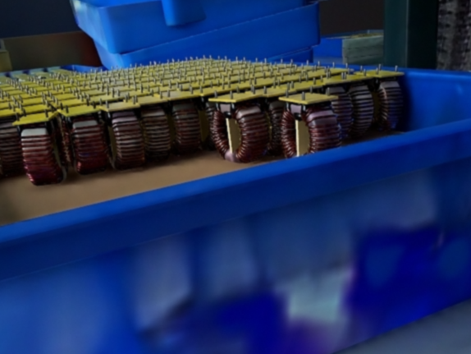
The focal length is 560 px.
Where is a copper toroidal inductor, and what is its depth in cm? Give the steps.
Position in the image: (80, 120)
Opposite edges: (78, 105), (91, 174)
Apparent span = sqrt((91 - 78)**2 + (174 - 105)**2) = 70 px
Actual span ~ 3.8 cm
Depth = focal length * actual span / apparent span = 560 * 3.8 / 70 = 30.4 cm
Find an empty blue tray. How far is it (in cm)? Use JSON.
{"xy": [130, 28], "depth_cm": 56.2}
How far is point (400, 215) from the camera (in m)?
0.195
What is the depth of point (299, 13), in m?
0.608
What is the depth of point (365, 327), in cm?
20.8
